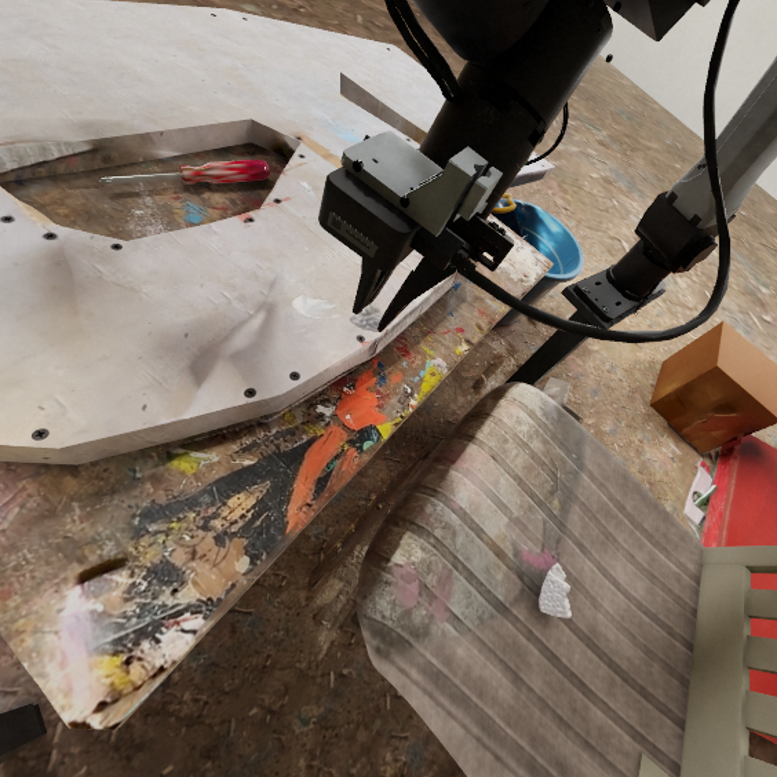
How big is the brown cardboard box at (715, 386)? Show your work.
Physical span ≈ 35.9 cm
Edges: (676, 351), (762, 429)
Apparent span = √((762 − 676)² + (429 − 351)²) = 116 px
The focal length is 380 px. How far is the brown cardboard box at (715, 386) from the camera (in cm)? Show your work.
Depth = focal length × physical span ÷ apparent span = 380 × 35.9 ÷ 116 = 117.6 cm
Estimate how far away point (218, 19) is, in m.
0.582
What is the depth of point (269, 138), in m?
0.486
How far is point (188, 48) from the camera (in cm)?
50.9
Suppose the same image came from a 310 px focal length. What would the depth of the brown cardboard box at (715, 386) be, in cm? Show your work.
Depth = focal length × physical span ÷ apparent span = 310 × 35.9 ÷ 116 = 95.9 cm
